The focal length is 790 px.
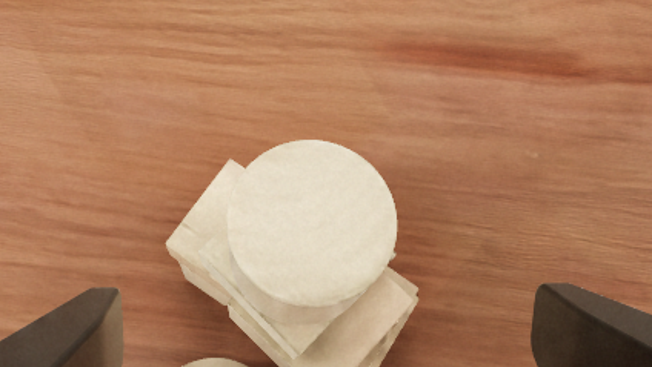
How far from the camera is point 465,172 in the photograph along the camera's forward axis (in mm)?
265

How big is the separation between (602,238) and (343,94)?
0.309 feet

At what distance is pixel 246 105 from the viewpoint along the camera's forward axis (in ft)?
0.867

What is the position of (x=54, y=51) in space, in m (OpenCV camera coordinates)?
(-0.093, -0.045, 0.263)

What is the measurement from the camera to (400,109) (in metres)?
0.269

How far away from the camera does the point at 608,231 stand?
0.264m

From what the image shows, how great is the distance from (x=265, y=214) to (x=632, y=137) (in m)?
0.181

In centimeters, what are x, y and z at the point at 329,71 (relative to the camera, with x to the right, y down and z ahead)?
(0.1, -3.8, 27.1)

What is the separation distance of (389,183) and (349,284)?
0.132 meters

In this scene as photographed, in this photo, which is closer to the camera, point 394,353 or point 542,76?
point 394,353

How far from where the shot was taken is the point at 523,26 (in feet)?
0.927

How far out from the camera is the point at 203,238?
0.206 meters

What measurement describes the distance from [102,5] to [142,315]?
0.109 meters

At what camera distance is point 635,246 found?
0.264m

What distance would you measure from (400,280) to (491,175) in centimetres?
7.2

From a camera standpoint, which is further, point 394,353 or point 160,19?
point 160,19

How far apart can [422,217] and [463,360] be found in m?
0.045

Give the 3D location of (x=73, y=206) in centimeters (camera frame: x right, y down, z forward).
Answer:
(-8.1, 0.8, 24.8)

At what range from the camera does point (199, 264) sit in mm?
204

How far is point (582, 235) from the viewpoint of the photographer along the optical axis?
263 millimetres
